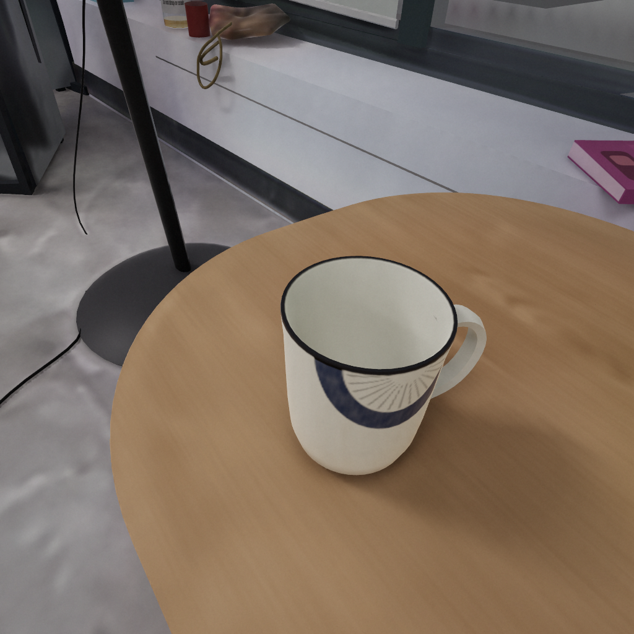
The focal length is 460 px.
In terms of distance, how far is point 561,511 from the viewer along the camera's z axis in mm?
240

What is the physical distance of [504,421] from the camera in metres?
0.281

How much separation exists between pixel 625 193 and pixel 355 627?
2.183 ft

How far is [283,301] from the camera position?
20.6cm

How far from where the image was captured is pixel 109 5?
24.72 inches

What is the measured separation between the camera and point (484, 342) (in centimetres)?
23.9

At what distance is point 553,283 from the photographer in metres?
0.391

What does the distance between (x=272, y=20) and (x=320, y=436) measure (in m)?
1.353

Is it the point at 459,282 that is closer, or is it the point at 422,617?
the point at 422,617

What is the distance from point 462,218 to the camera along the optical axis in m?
0.470

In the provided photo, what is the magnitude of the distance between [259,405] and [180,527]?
82 mm

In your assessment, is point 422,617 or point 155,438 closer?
point 422,617

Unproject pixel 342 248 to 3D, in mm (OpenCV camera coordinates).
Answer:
(23, -63, 419)

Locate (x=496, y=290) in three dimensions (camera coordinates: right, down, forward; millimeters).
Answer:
(150, -22, 381)

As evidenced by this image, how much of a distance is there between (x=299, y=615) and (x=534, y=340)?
9.65 inches

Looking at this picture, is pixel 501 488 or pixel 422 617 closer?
pixel 422 617

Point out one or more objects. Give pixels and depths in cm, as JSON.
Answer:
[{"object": "red cylinder", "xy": [195, 10], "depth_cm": 128.4}, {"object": "white mug", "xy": [357, 336], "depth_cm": 27.0}]

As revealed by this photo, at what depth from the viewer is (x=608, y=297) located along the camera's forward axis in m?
0.380
